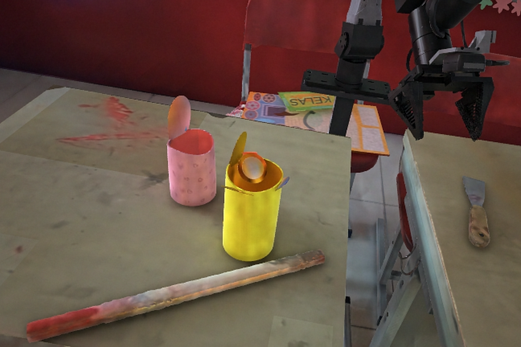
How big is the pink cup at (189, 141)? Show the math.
True size ≈ 15.2 cm
Opposite edges: (187, 98), (194, 206)
Size in the image = √((194 − 187)² + (206 − 98)²) = 108 px
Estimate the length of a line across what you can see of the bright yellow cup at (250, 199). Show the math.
True size ≈ 13.6 cm
Opposite edges: (236, 259), (261, 157)
Size in the image = √((261 − 236)² + (259 − 157)²) = 105 px
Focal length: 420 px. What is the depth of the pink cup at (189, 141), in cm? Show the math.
Depth = focal length × true size / size in the image = 420 × 15.2 / 108 = 59.1 cm
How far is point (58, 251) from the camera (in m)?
0.510
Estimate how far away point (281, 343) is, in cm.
45.5
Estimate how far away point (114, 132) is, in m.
0.719
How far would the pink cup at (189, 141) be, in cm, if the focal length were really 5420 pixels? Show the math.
Depth = focal length × true size / size in the image = 5420 × 15.2 / 108 = 762.8 cm
